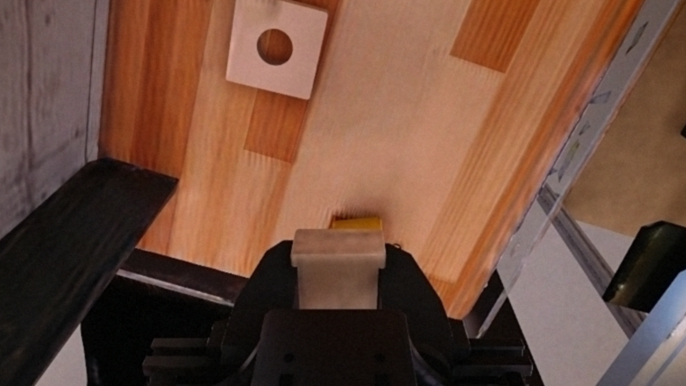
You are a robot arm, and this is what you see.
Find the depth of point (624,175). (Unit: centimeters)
Approx. 68.5 centimeters.
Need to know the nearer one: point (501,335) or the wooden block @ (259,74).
The wooden block @ (259,74).
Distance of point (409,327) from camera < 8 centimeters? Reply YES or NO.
NO.
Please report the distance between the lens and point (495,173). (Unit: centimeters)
Approx. 28.4 centimeters.
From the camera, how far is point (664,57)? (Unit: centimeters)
Approx. 60.8 centimeters.
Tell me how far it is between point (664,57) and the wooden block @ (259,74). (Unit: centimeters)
Approx. 57.6 centimeters.
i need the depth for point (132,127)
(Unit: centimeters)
Approx. 27.6 centimeters.
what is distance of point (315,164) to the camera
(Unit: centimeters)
Approx. 28.4 centimeters.
